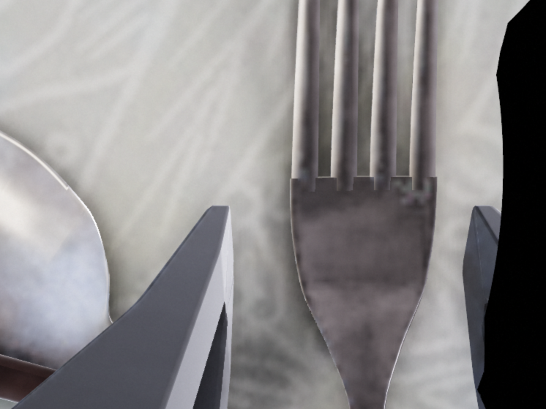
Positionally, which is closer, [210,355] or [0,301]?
[210,355]

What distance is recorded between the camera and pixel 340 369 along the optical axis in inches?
5.51

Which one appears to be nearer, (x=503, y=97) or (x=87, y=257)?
(x=503, y=97)

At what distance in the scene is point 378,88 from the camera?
0.444ft

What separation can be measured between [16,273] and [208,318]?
56 mm

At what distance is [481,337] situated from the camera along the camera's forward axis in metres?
0.122

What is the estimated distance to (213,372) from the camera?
0.119 meters

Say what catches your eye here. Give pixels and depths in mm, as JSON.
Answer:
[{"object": "silver steel fork", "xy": [389, 252], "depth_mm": 142}]

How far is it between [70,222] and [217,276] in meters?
0.042

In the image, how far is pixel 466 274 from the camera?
132mm

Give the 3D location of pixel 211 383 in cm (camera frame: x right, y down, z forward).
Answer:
(-0.8, 2.5, 11.8)

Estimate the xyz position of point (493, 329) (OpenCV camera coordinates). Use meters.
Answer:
(0.005, 0.003, 0.017)

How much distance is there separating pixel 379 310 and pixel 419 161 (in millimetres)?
26

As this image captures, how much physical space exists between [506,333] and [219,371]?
0.104 m

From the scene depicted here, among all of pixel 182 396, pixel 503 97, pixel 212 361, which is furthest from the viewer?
pixel 212 361

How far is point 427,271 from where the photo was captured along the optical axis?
142mm

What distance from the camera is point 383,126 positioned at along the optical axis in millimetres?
137

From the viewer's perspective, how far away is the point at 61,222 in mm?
142
